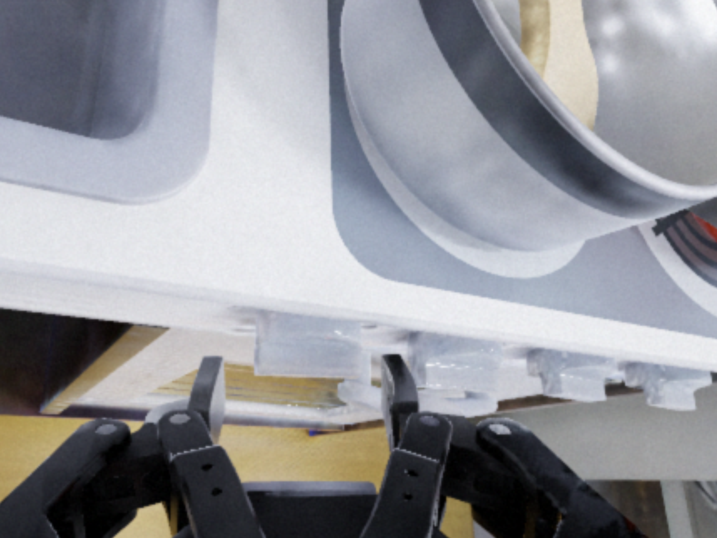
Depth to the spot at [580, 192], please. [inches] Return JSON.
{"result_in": 6.2}
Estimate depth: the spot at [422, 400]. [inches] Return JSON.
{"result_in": 7.3}
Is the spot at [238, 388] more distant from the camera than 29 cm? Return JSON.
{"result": true}
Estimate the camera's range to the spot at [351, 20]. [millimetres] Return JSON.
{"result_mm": 179}
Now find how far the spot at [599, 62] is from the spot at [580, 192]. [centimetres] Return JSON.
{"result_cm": 11.3}
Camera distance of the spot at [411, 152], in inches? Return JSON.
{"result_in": 6.8}
